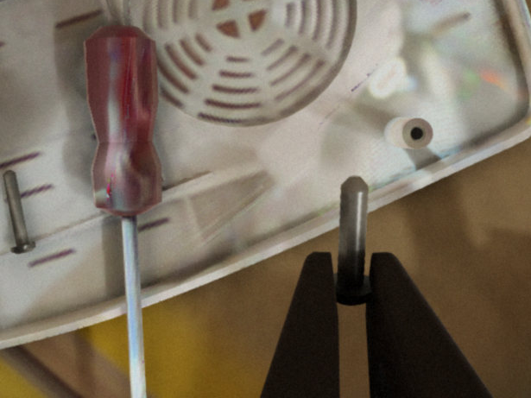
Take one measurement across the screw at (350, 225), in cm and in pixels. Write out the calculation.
Physical size ≈ 1.8 cm
Endpoints: (349, 177), (353, 305)
Size in pixels = √((353 - 349)² + (305 - 177)²) = 128 px
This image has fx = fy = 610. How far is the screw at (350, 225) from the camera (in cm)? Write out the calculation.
Distance = focal length × physical size / size in pixels = 610 × 1.8 / 128 = 8.6 cm
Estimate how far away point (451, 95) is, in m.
0.20
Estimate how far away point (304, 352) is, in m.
0.06
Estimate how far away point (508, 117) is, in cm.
19.6
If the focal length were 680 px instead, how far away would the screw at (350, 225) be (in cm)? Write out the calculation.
Distance = focal length × physical size / size in pixels = 680 × 1.8 / 128 = 9.6 cm
